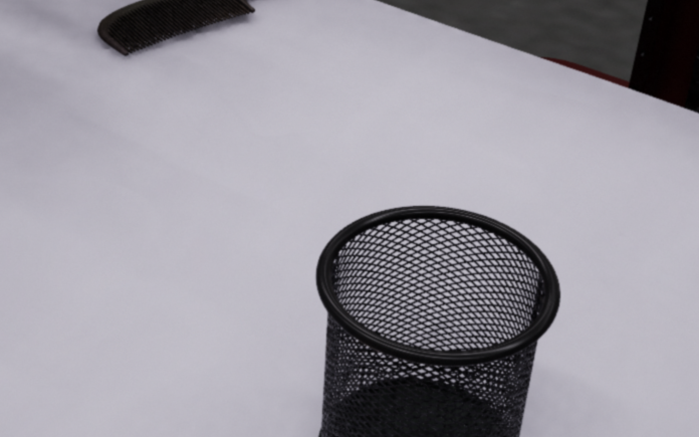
[request] Estimate the camera's range to the black mesh cup at pixel column 429, row 432. [millimetres] Format: JSON
[reply] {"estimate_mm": 413}
[request] depth from camera for pixel column 33, row 139
[millimetres] Format: JSON
[reply] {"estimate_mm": 669}
[request] Looking at this photo, is pixel column 57, row 370 farther from the camera than pixel column 132, row 241? Format: JSON
[reply] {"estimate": false}
[request] How far is pixel column 57, row 370 to the black mesh cup at pixel column 429, row 432? [millimetres] Format: JSON
[reply] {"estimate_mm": 190}
[request] Looking at this photo, what's the depth of pixel column 54, row 342? [millimetres] Format: JSON
[reply] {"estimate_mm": 529}
[request] Checking: how far is pixel column 99, row 265 from my camera right now? [millimetres] Format: JSON
[reply] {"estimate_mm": 576}
[request] Depth of pixel column 331, row 179 from the viewer? [millimetres] Format: JSON
[reply] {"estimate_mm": 650}
[request] I want to know how far pixel column 7, row 158 is from the camera. [millimetres] Format: JSON
[reply] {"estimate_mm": 651}
